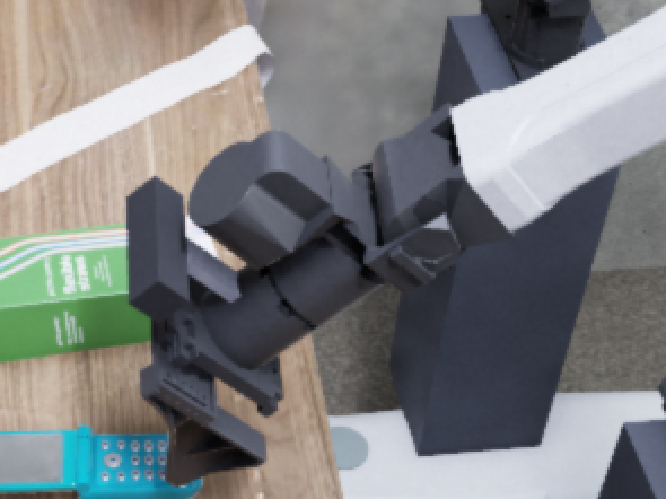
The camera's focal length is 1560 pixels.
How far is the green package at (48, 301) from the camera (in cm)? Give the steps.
Real size ≈ 9.4 cm
Opposite edges: (39, 232), (56, 354)
Size in the image = √((56 − 39)² + (354 − 232)²) = 123 px
Distance from the camera = focal length × real size ÷ size in the image = 1560 × 9.4 ÷ 123 = 119.2 cm
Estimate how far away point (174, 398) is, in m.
0.922
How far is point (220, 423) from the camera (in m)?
0.949
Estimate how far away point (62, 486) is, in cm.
105.6
